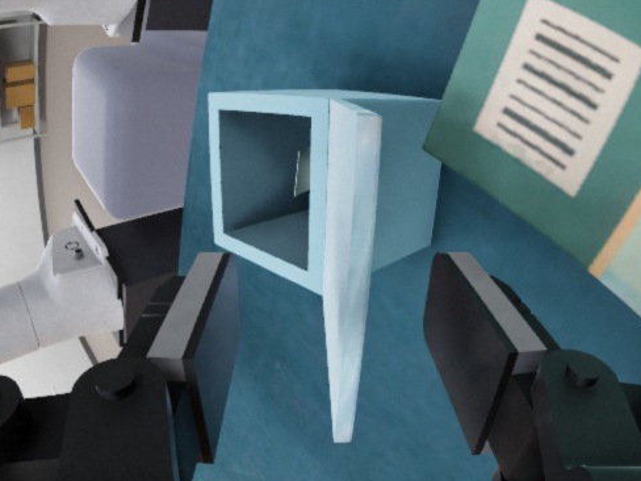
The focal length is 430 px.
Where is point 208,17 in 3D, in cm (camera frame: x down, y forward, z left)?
(-23.5, 40.4, 11.4)

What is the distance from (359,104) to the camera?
0.464 feet

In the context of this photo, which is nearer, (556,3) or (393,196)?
(556,3)

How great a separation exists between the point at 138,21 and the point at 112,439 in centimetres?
43.0

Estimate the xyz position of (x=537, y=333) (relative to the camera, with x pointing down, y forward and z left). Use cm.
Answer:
(1.5, 6.6, -3.7)

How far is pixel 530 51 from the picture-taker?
6.7cm

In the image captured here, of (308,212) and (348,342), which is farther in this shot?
(308,212)

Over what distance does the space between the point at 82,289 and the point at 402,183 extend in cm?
54.9

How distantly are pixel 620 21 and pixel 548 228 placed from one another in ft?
0.131

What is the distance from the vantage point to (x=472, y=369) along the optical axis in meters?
0.067

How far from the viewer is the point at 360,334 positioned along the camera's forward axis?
0.079m

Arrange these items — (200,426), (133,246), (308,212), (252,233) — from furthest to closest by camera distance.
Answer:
(133,246), (308,212), (252,233), (200,426)

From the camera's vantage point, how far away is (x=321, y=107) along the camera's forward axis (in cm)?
13.3

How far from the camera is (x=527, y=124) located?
0.234 ft

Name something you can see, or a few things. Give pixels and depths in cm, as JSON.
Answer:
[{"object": "small light blue box", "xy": [389, 214], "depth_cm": 17.4}]

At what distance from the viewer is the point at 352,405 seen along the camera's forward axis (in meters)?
0.085

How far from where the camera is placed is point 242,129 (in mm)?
184
